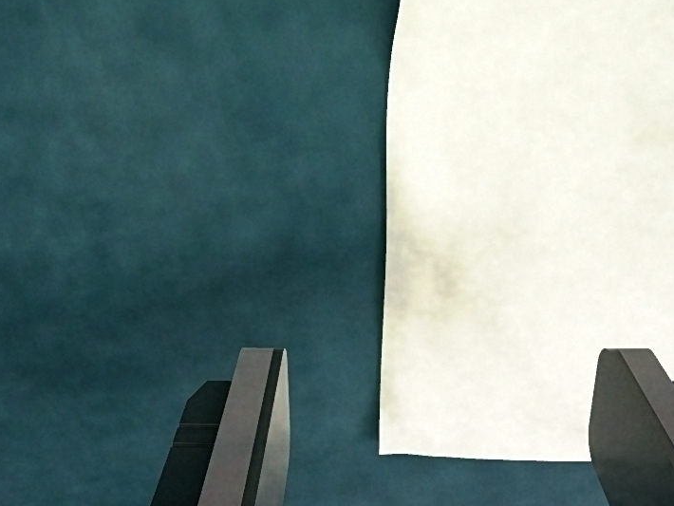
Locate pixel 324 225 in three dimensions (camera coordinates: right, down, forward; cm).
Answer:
(-0.3, -0.6, 18.4)

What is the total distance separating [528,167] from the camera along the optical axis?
175mm

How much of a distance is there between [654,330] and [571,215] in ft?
0.124

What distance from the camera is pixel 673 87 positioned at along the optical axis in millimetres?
165

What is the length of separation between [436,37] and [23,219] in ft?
0.337

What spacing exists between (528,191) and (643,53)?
0.124ft

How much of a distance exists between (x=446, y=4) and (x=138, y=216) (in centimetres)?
8.5

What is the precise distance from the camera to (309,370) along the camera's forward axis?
0.662 feet

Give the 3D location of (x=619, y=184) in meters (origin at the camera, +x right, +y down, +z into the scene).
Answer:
(0.064, -0.015, 0.177)

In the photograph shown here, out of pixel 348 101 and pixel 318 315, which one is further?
pixel 318 315

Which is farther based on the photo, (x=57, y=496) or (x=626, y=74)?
(x=57, y=496)

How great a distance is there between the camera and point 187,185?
181mm

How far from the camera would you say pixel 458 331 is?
0.189 meters

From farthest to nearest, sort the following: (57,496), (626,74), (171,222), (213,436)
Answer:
(57,496), (171,222), (626,74), (213,436)

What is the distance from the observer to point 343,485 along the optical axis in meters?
0.217

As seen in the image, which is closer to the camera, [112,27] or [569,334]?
[112,27]

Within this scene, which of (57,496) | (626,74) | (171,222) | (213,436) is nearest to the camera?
(213,436)

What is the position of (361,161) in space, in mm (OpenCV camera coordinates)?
(5, -20, 177)

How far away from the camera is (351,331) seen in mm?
196

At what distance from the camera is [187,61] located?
16.8 centimetres

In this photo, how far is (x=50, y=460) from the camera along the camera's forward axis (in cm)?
21.6

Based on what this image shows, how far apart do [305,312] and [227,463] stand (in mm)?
95

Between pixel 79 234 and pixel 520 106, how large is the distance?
105mm
